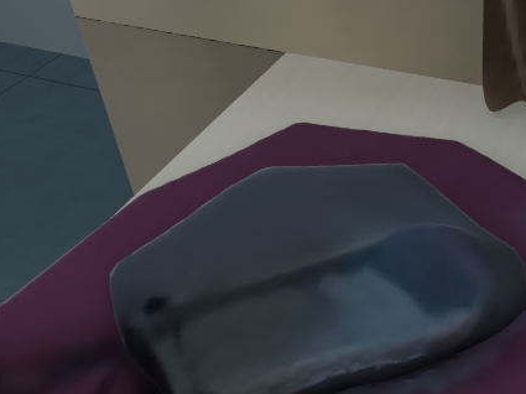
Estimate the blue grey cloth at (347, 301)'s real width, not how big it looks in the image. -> ~0.175 m.
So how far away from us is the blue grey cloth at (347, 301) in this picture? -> ~0.335 m.
